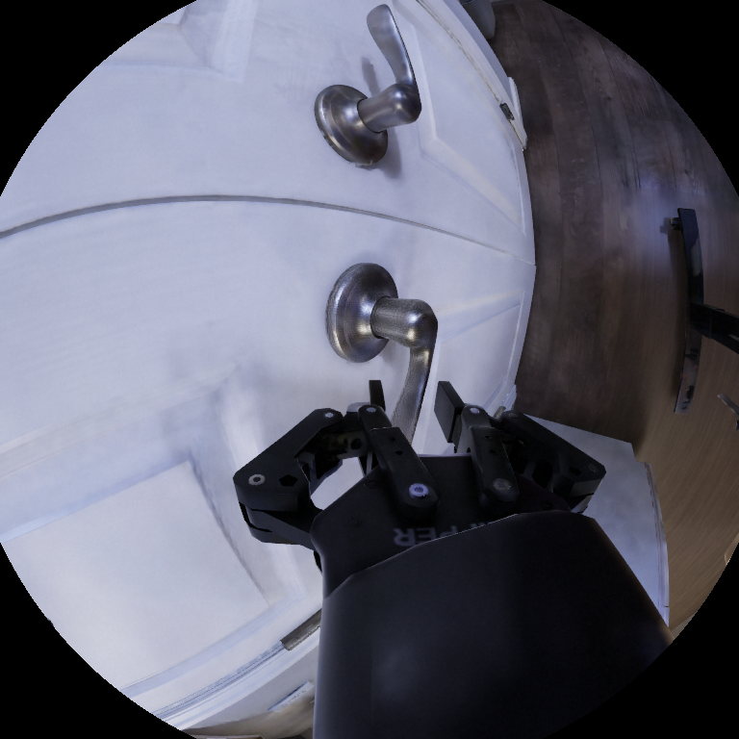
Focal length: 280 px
Prompt: Depth reading at the surface at (325, 391), in inches?
Response: 7.1 in.

Prompt: What lateral and vertical jog brings the TCP onto the line toward the surface at (361, 332), in inches?
Response: 1.1 in to the left, 1.4 in up.

Prompt: How far ahead of your fingertips is the surface at (361, 332), counting only the way the gripper faces, in inches?
Response: 0.4 in.

Prompt: What's the fingertip-to-target distance if the target is the surface at (398, 284), in inches?
Response: 3.5 in.

Prompt: Sideways distance, fingertips to the surface at (325, 391), in inches?
Response: 2.1 in to the left.

